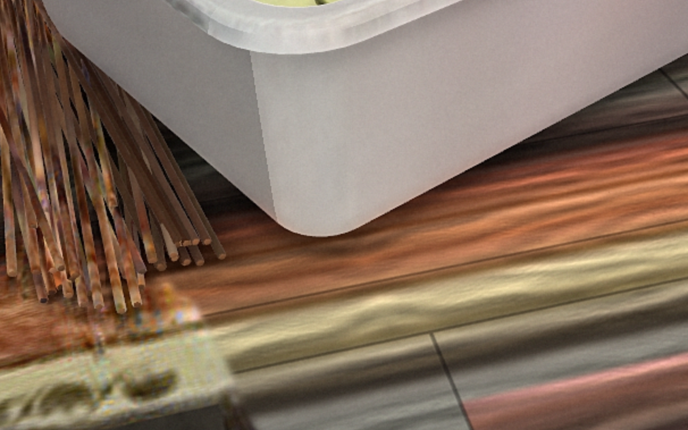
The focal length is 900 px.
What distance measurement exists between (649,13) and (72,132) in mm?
215

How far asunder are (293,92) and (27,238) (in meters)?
0.112

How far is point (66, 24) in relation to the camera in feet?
1.206

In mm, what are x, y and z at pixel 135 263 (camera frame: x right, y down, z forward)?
(-66, 15, 285)

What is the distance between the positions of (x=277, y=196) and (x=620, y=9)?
0.134 meters

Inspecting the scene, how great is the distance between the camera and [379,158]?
10.49 inches

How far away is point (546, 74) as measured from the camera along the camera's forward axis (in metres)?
0.298

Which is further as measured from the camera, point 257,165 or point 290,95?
point 257,165

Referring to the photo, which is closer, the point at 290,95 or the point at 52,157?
the point at 290,95

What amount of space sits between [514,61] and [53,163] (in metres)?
0.163

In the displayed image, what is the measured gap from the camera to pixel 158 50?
0.955ft

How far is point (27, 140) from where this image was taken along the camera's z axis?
1.105ft

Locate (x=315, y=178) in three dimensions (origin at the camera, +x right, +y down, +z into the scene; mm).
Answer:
(-8, -10, 259)

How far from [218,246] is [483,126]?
0.309 feet

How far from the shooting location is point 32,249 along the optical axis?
28.6 centimetres

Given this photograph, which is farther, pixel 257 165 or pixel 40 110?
pixel 40 110

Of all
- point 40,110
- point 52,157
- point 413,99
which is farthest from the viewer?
point 40,110

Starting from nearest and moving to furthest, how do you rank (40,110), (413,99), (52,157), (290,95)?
(290,95), (413,99), (52,157), (40,110)

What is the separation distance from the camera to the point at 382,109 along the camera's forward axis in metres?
0.253

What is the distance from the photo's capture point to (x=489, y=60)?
0.272 metres

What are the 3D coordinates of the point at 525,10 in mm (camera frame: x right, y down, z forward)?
(54, -61, 269)

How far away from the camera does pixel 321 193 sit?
264 millimetres

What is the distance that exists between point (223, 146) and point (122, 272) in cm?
5.1
